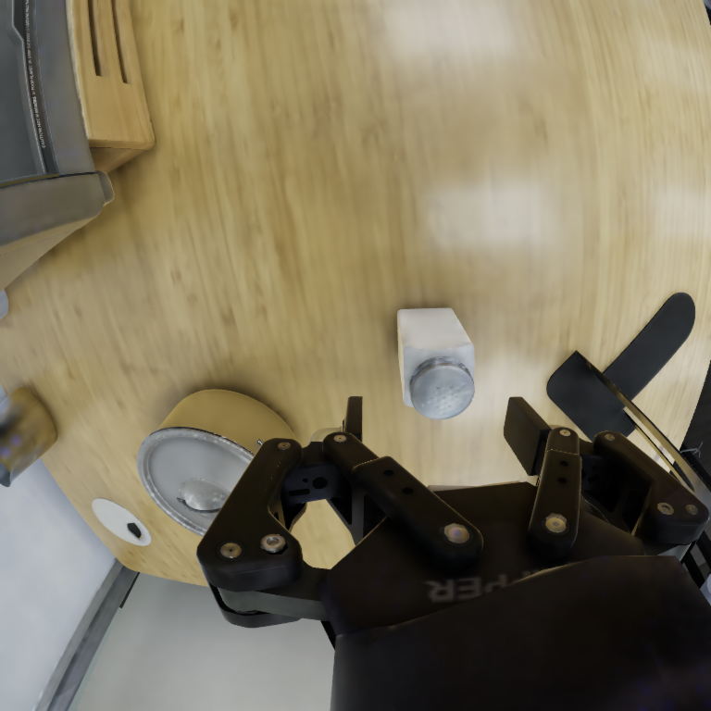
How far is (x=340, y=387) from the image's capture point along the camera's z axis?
0.243 metres

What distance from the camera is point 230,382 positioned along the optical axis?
24.8 cm

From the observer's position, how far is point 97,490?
33.3 centimetres

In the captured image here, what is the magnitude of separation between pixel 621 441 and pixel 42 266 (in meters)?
0.392

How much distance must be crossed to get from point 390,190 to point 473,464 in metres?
0.212

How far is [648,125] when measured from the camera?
144mm

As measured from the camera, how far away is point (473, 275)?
204 mm

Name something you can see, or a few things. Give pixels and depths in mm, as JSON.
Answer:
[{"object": "pot", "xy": [241, 413], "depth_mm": 227}, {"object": "black metal bookend", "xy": [629, 372], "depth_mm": 221}, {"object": "white salt shaker", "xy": [445, 331], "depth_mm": 181}]

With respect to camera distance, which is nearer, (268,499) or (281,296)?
(268,499)

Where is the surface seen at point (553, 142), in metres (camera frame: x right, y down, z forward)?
(0.116, -0.125, 0.162)

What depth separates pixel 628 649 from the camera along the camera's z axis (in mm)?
21

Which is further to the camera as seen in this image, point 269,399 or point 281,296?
point 269,399

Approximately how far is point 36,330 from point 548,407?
44.7 cm

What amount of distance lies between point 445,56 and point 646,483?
0.221 meters

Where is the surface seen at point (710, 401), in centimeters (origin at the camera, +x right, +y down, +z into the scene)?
(174.0, 22.5, 113.2)

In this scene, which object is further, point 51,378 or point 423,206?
point 51,378

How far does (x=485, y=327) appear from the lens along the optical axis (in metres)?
0.217

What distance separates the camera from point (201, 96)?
0.531 ft
